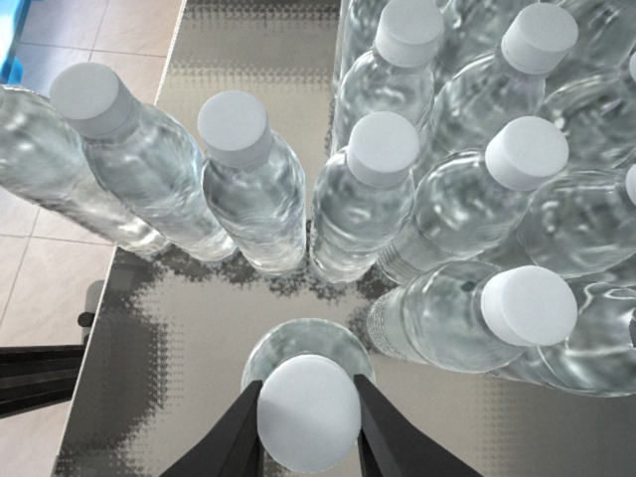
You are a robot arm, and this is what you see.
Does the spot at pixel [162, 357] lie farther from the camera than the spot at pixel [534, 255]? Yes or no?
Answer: Yes.
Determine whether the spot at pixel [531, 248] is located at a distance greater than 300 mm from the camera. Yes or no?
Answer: No.
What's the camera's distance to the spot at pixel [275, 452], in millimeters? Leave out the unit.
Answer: 91
